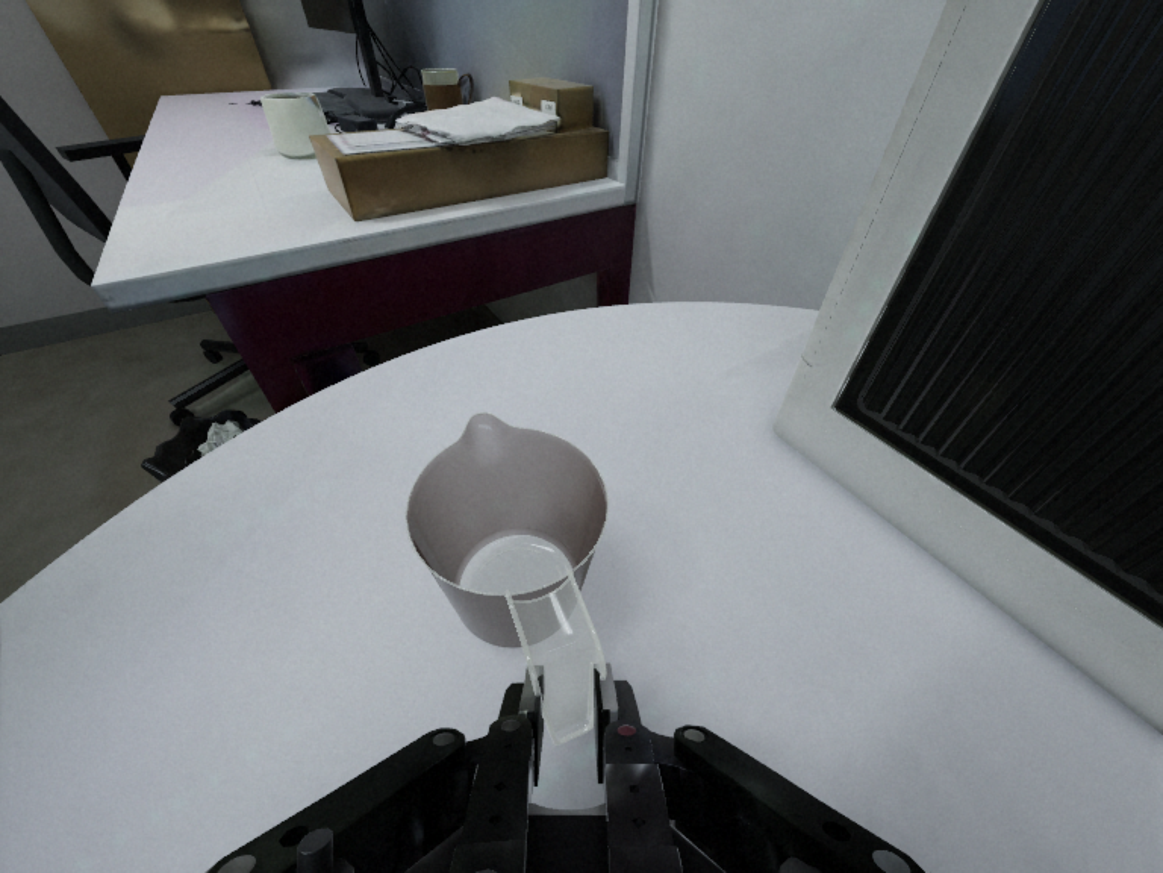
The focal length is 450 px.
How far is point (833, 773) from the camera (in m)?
0.191
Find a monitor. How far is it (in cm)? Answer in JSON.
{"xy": [320, 12], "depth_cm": 125.0}
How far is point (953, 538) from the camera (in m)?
0.253
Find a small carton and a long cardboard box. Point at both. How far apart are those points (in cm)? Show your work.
Small carton: at (571, 114), depth: about 75.1 cm
Long cardboard box: at (442, 172), depth: about 67.2 cm
Difference in the image plane: about 23.8 cm
Depth difference = 75.1 - 67.2 = 7.9 cm
Total distance = sqrt(difference in the image plane^2 + depth difference^2) = sqrt(23.8^2 + 7.9^2) = 25.1 cm
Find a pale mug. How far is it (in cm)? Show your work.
Position in the image: (306, 111)
Edge pixels: (288, 92), (308, 158)
Span in pixels = sqrt((308 - 288)^2 + (158 - 92)^2) = 69 px
Physical span: about 14.4 cm
Depth = focal length * physical span / span in pixels = 450 * 14.4 / 69 = 93.9 cm
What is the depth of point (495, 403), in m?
0.367
